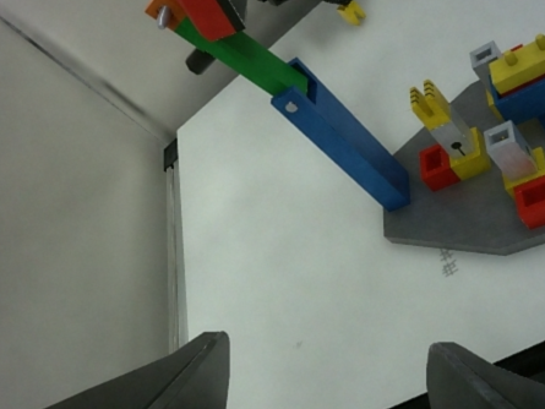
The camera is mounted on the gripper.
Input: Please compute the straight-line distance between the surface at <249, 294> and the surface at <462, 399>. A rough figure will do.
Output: About 55 centimeters.
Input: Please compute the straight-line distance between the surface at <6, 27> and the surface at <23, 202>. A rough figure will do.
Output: About 35 centimeters.
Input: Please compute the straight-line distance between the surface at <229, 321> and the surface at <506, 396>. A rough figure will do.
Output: About 57 centimeters.
